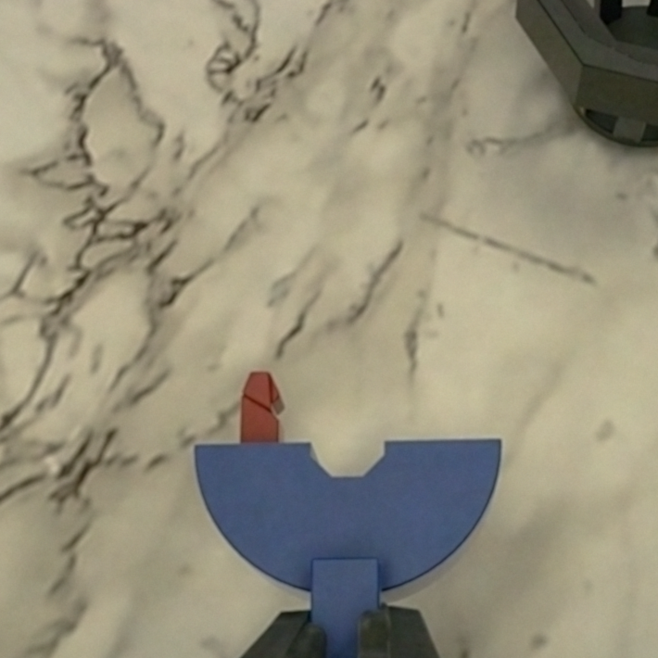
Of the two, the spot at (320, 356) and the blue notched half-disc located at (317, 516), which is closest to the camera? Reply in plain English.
The blue notched half-disc located at (317, 516) is the nearer one.
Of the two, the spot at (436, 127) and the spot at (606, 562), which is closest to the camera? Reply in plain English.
The spot at (606, 562) is the nearer one.
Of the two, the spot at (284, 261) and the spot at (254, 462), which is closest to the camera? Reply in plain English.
The spot at (254, 462) is the nearer one.
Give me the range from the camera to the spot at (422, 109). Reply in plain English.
That's 22.5 cm.
